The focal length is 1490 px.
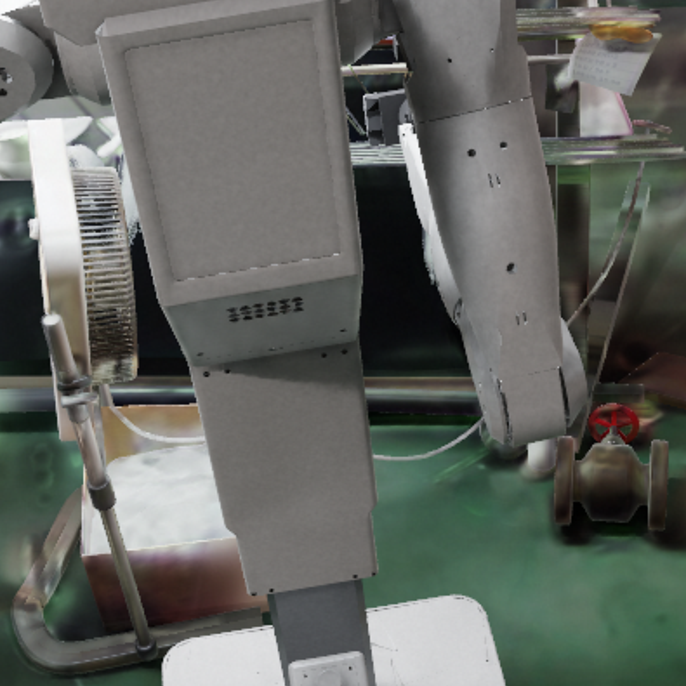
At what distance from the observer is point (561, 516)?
8.603ft

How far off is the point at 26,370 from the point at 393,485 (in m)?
0.876

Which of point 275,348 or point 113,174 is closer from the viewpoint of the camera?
point 275,348

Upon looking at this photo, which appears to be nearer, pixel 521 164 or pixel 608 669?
pixel 521 164

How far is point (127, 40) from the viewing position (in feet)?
3.762

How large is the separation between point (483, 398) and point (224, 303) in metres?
0.320

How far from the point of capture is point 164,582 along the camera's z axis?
2538 mm

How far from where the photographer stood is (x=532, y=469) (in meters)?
2.810

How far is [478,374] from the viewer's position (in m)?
1.508

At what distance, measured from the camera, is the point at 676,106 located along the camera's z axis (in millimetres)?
3683

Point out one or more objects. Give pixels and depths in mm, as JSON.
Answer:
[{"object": "reddish-brown plate", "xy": [681, 391], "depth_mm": 2896}, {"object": "metal valve", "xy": [610, 495], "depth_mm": 2594}]

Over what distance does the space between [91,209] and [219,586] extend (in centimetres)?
75.8

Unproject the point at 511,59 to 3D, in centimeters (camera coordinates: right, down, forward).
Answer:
(15.4, -26.0, 138.5)

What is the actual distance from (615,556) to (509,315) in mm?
1311

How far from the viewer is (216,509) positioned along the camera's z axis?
8.328 feet

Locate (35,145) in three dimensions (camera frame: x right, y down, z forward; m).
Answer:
(-0.453, -0.292, 2.192)

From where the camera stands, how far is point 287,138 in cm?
122.6

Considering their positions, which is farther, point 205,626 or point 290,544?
point 205,626
